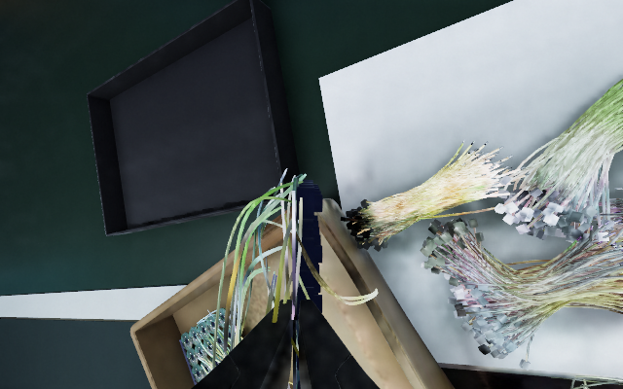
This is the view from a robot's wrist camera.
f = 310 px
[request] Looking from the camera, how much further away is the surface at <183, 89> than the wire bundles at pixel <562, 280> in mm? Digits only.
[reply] 183
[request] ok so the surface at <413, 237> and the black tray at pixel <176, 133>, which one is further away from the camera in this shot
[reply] black tray at pixel <176, 133>
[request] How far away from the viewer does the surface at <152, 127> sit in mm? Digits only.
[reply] 388
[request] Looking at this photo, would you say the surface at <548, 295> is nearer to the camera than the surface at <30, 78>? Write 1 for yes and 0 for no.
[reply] 1
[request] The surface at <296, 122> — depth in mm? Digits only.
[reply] 293
